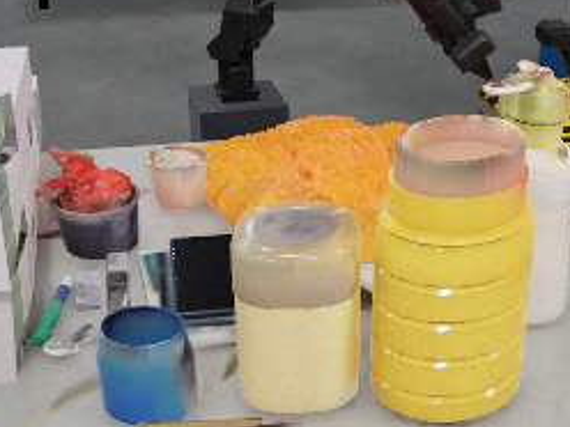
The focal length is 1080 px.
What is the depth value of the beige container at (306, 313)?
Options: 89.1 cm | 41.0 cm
89.1 cm
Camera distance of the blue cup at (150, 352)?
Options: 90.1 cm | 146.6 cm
90.1 cm
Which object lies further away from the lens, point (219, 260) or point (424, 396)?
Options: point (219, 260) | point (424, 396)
point (219, 260)
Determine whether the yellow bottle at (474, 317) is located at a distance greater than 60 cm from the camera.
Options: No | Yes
Yes
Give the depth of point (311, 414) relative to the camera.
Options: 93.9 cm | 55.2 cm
93.9 cm
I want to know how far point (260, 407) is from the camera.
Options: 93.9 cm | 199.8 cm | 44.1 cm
93.9 cm
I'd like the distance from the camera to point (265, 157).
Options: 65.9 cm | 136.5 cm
136.5 cm
